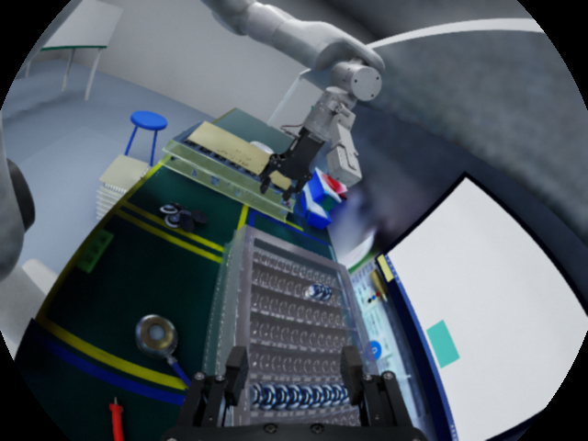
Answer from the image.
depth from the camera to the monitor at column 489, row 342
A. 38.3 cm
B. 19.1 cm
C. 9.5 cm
B
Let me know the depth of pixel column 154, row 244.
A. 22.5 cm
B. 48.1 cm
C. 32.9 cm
C
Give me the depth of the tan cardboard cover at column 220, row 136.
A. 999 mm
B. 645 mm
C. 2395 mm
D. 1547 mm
B
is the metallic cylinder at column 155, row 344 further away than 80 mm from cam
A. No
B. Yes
B
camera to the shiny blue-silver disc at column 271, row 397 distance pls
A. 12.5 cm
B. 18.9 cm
B
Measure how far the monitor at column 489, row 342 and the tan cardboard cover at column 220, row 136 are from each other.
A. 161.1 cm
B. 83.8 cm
B
